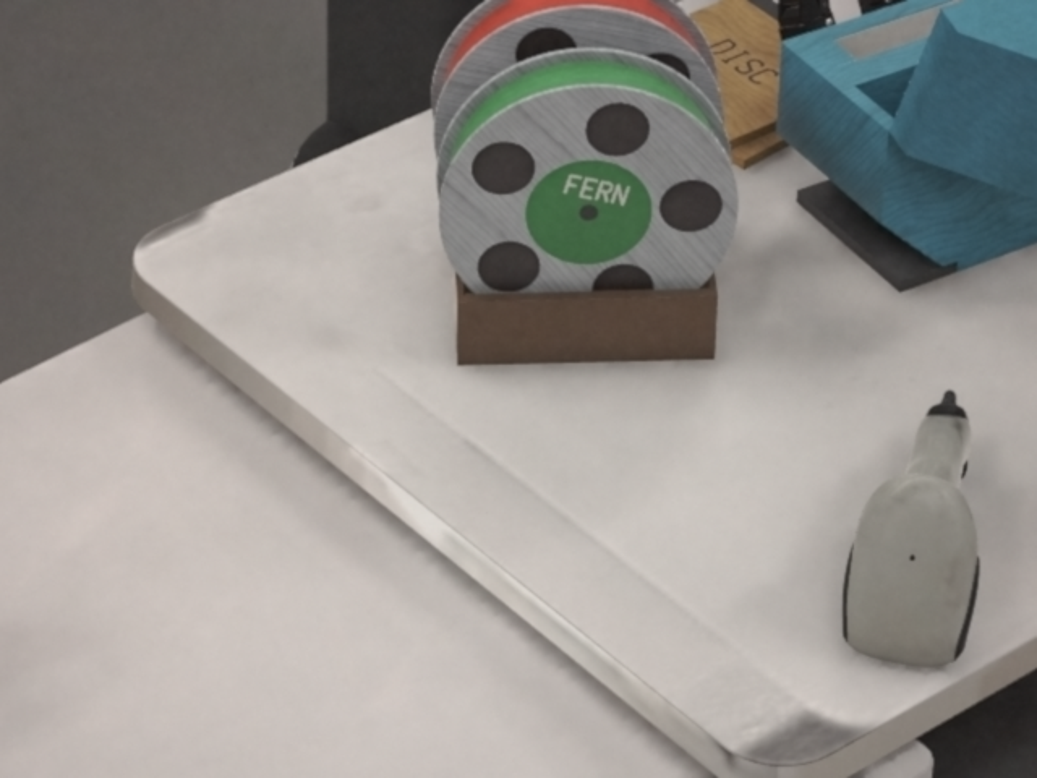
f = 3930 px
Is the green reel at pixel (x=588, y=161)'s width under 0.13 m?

nope

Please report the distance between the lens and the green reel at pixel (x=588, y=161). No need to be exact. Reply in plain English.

The green reel at pixel (x=588, y=161) sits 2.2 m from the camera.

